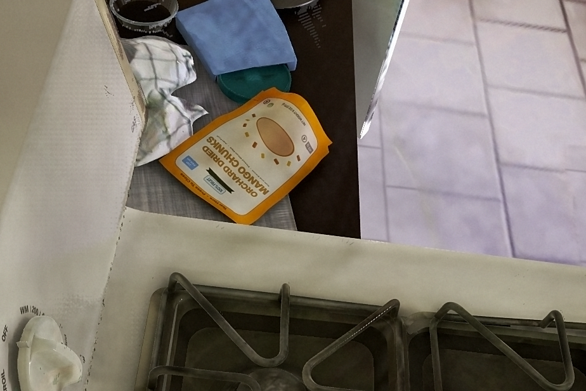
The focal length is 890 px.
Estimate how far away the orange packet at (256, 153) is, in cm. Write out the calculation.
True span ≈ 18.4 cm
Edges: (199, 196), (313, 111)
Span in pixels = √((313 - 199)² + (196 - 111)²) = 142 px
Depth = focal length × true span / span in pixels = 890 × 18.4 / 142 = 115.3 cm
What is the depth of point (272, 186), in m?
1.112
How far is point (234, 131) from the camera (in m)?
1.115
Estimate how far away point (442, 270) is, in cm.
86.1
